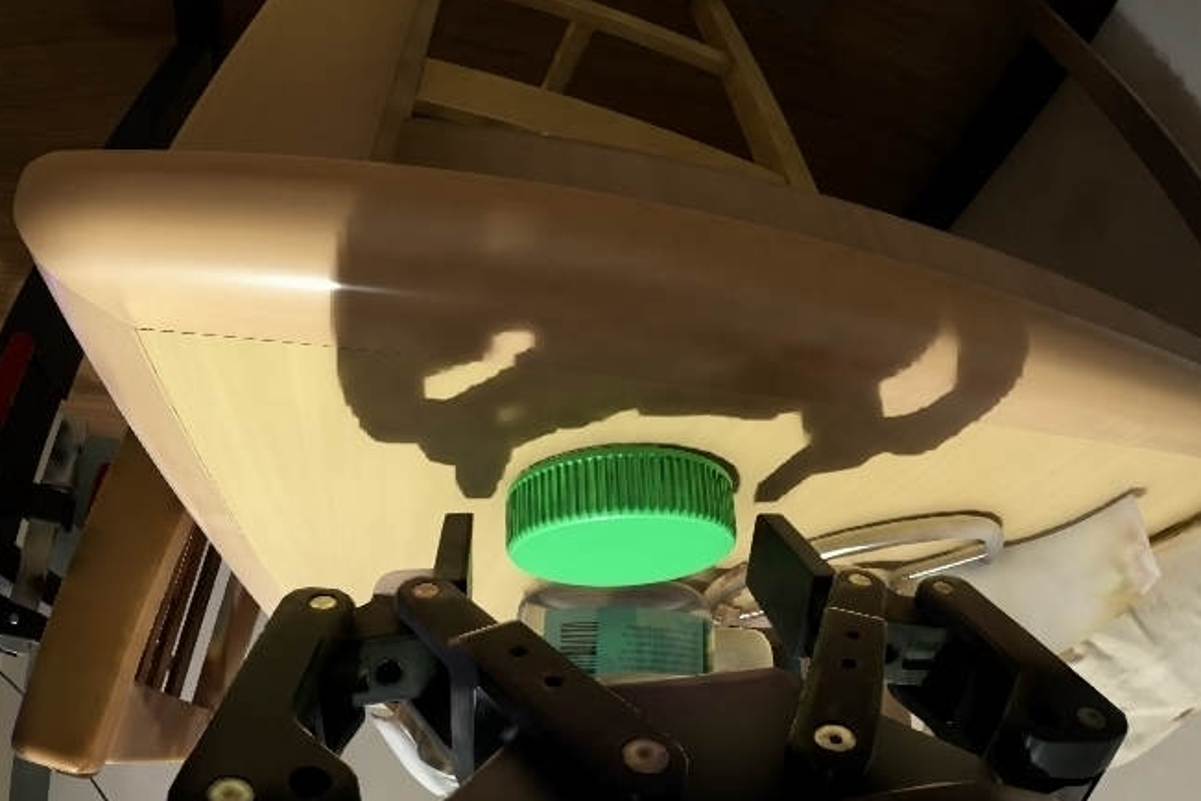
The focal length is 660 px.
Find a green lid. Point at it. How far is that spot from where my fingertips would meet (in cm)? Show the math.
Where the fingertips would meet: at (611, 536), depth ≈ 17.2 cm
Green lid: at (587, 543), depth ≈ 15.6 cm
Forward = object depth - fingertip depth = 15.6 - 17.2 = -1.6 cm
Right of the fingertips ≈ -0.9 cm
Down from the fingertips ≈ -0.2 cm
Distance = √(forward² + right² + down²) = √((-1.6)² + (-0.9)² + (-0.2)²) = 1.8 cm
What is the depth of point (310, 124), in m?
0.13
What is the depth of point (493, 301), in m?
0.11
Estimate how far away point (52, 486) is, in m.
0.35
